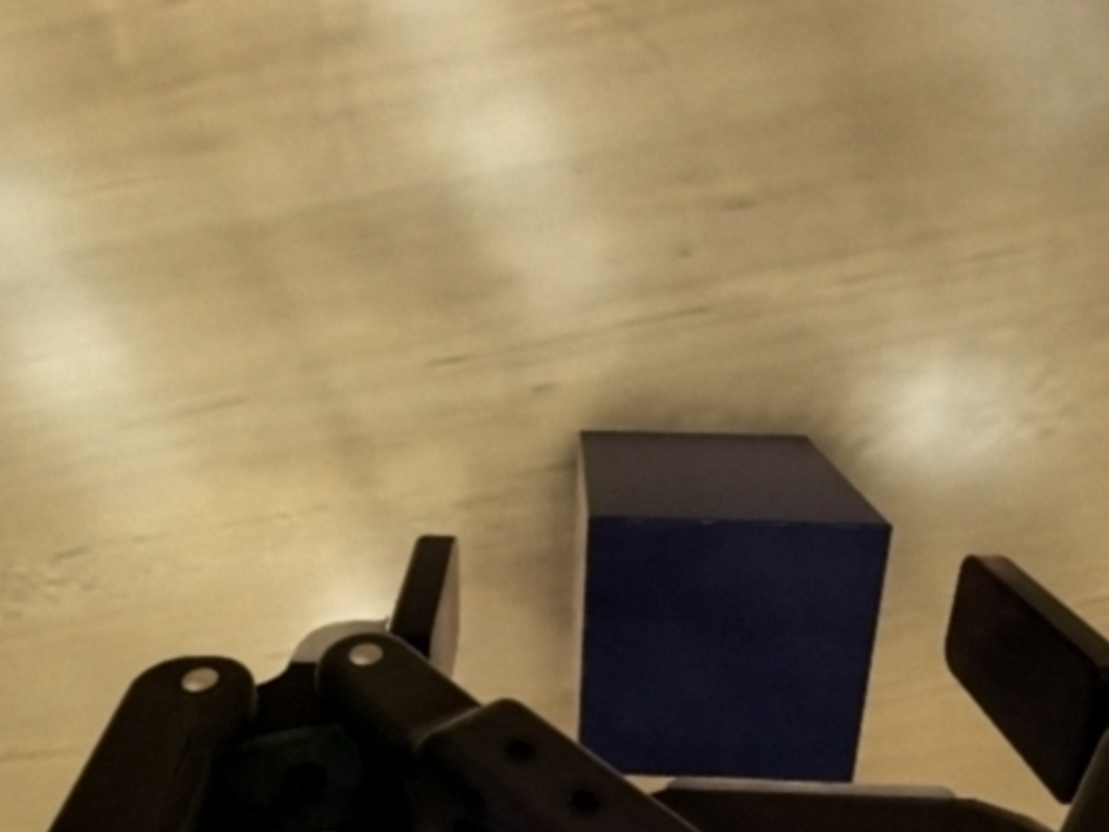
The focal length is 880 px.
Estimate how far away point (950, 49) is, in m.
0.165
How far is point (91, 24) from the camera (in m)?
0.169
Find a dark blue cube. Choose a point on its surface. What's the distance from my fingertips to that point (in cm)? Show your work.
Where the fingertips would meet: at (692, 559), depth ≈ 16.5 cm
Dark blue cube: at (727, 549), depth ≈ 14.2 cm
Ahead = object depth − fingertip depth = 14.2 − 16.5 = -2.3 cm
Right of the fingertips ≈ 0.1 cm
Down from the fingertips ≈ -0.5 cm
Straight-line distance = √(ahead² + right² + down²) = √((-2.3)² + 0.1² + (-0.5)²) = 2.4 cm
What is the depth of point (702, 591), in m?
0.145
